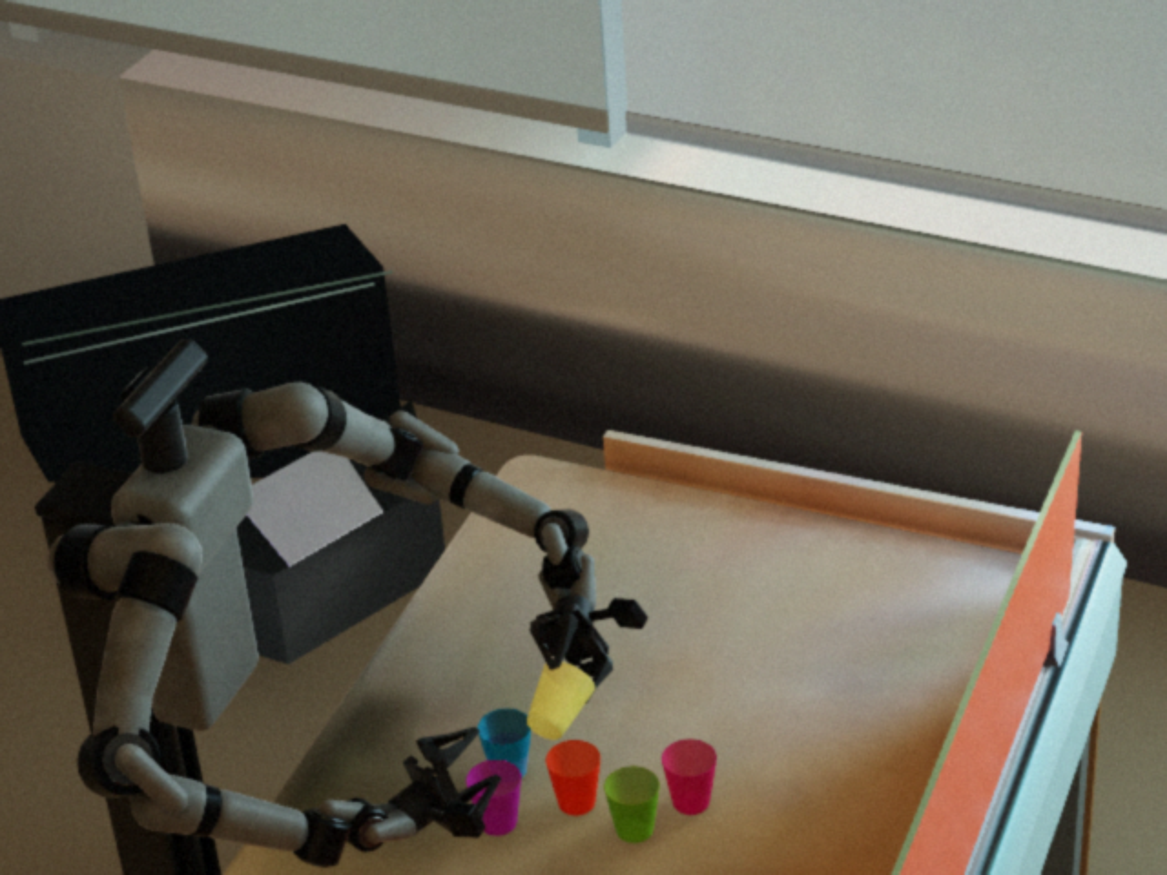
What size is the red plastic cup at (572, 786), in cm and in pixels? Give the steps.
Actual span ≈ 10.4 cm
Edge pixels: (572, 740), (572, 814)
Span in pixels = 814 - 740 = 74 px
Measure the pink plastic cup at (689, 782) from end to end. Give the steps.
Actual span ≈ 10.6 cm
Edge pixels: (689, 738), (689, 814)
Span in pixels = 814 - 738 = 76 px
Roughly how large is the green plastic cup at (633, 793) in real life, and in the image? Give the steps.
Actual span ≈ 10.4 cm
Edge pixels: (626, 767), (646, 840)
Span in pixels = √((646 - 626)² + (840 - 767)²) = 76 px
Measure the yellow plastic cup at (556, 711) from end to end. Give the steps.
Actual span ≈ 10.3 cm
Edge pixels: (548, 737), (573, 665)
Span in pixels = √((573 - 548)² + (737 - 665)²) = 76 px
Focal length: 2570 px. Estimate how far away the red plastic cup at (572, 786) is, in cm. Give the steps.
Distance = focal length · actual span / span in pixels = 2570 · 10.4 / 74 = 361.2 cm
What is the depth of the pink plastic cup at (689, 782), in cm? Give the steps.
Distance = focal length · actual span / span in pixels = 2570 · 10.6 / 76 = 358.4 cm
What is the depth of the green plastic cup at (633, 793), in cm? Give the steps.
Distance = focal length · actual span / span in pixels = 2570 · 10.4 / 76 = 351.7 cm
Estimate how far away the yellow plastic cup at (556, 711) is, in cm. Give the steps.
Distance = focal length · actual span / span in pixels = 2570 · 10.3 / 76 = 348.3 cm
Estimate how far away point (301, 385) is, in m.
3.473
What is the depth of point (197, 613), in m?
3.455
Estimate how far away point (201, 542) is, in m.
3.364
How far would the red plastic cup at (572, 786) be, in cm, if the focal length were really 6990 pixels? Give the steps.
Distance = focal length · actual span / span in pixels = 6990 · 10.4 / 74 = 982.4 cm
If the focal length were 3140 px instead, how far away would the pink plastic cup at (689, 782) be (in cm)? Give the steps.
Distance = focal length · actual span / span in pixels = 3140 · 10.6 / 76 = 437.9 cm
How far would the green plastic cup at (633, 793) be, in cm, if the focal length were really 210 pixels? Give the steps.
Distance = focal length · actual span / span in pixels = 210 · 10.4 / 76 = 28.7 cm
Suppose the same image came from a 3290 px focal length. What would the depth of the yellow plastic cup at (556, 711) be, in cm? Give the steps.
Distance = focal length · actual span / span in pixels = 3290 · 10.3 / 76 = 445.9 cm
